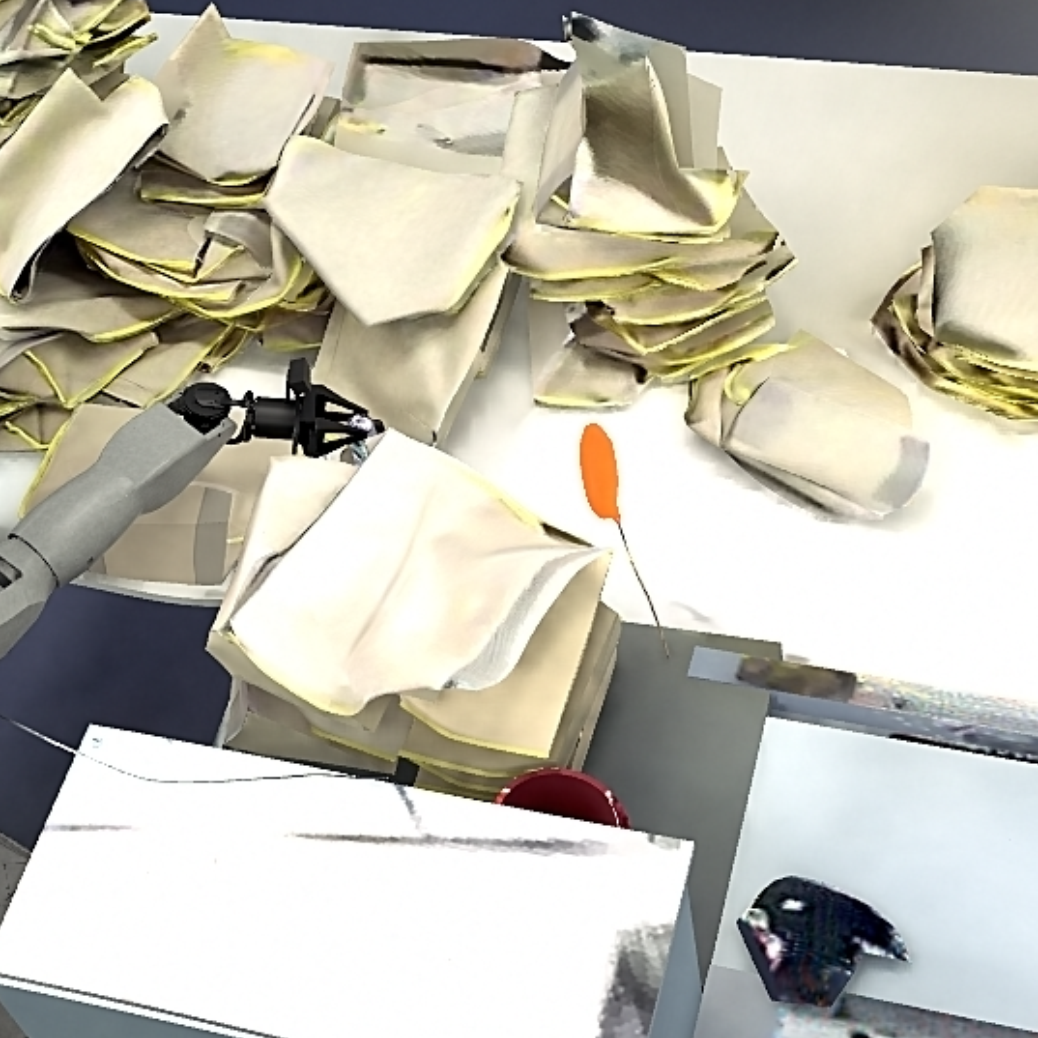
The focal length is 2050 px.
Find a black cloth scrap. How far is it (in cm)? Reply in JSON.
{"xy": [828, 922], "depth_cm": 234.4}
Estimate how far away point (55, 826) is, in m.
2.120
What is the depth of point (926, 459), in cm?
272.6
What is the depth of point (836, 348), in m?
2.953
